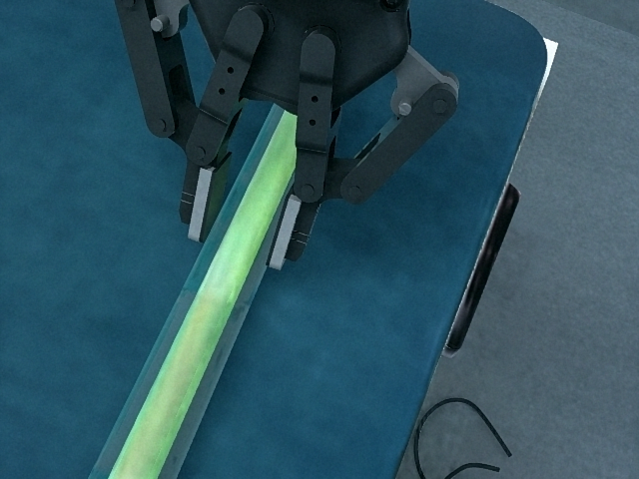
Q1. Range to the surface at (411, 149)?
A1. It's 25.8 cm away.

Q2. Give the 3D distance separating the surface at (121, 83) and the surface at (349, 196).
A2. About 18.1 cm apart.

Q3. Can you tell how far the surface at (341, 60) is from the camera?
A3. It's about 24.8 cm away.

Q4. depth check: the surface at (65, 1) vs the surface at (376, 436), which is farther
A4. the surface at (65, 1)

